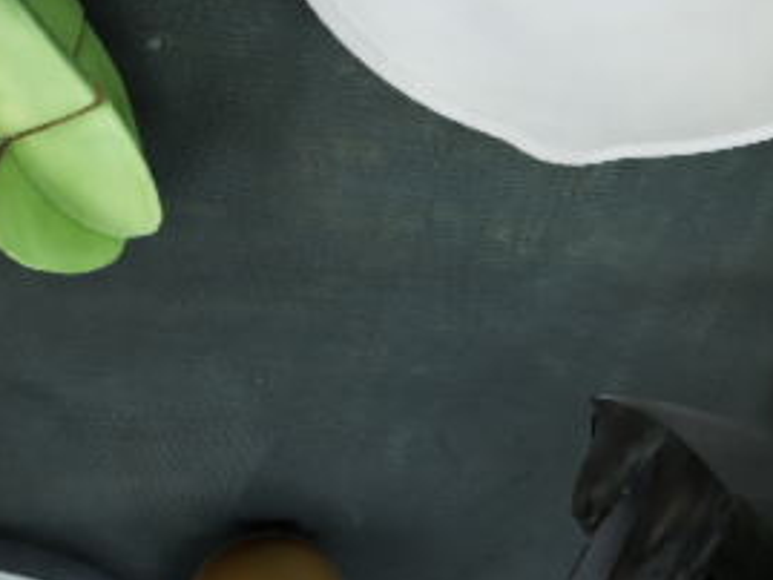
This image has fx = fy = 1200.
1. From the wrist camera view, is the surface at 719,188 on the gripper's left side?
no
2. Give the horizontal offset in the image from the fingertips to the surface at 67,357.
left by 4.3cm
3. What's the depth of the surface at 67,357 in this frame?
27.6cm
